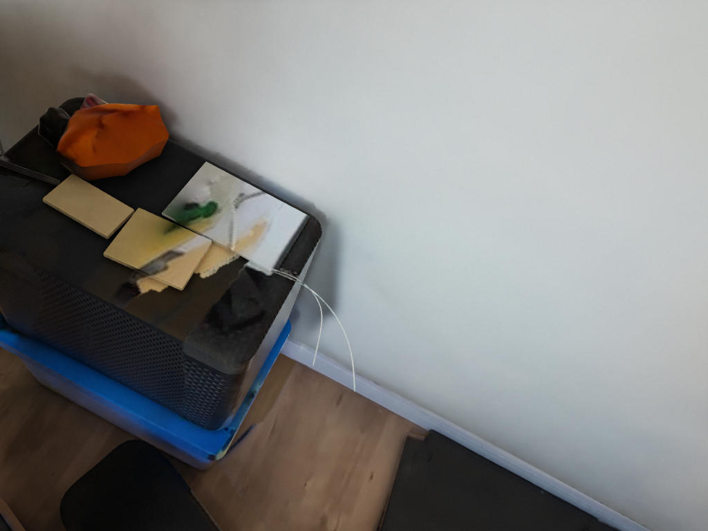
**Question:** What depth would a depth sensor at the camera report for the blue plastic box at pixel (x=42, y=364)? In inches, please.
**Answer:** 37.8 inches

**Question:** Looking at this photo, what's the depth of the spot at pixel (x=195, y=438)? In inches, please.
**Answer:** 38.1 inches

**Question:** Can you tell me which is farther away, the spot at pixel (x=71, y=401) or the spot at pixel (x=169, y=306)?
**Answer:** the spot at pixel (x=71, y=401)

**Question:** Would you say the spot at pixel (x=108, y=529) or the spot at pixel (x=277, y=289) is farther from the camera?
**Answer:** the spot at pixel (x=108, y=529)

